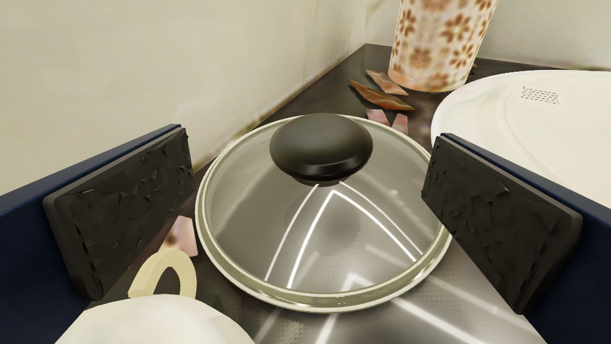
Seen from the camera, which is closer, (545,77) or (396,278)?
(396,278)

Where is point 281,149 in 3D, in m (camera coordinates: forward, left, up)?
(0.131, 0.012, 0.012)

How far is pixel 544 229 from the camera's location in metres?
0.048

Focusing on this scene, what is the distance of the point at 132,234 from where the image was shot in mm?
62

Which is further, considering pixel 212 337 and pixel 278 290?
pixel 278 290

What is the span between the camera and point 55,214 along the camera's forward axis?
4.3 cm

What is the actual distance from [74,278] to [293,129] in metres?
0.111

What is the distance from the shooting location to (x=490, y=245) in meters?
0.061

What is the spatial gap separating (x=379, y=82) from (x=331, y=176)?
0.188 metres

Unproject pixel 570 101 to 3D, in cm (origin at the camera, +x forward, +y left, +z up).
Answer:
(19.3, -20.5, 5.5)

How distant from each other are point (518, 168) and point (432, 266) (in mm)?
71

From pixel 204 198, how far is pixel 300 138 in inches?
2.70

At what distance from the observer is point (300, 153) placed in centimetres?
12.7

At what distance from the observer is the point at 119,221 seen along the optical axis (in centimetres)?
5.7

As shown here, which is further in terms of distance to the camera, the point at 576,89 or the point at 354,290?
the point at 576,89

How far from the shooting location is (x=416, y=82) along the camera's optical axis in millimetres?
251

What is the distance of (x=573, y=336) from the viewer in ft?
0.144
